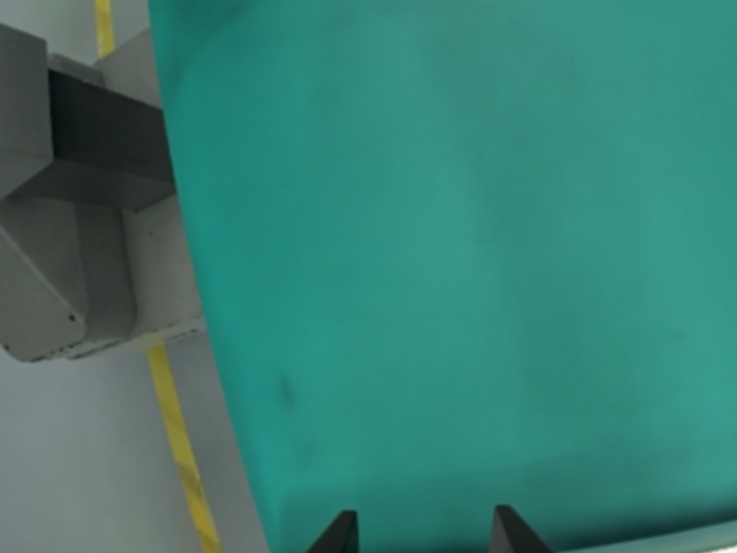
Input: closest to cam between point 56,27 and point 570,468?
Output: Point 570,468
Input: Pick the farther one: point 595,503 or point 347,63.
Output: Point 347,63
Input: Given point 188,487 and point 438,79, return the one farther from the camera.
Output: Point 188,487
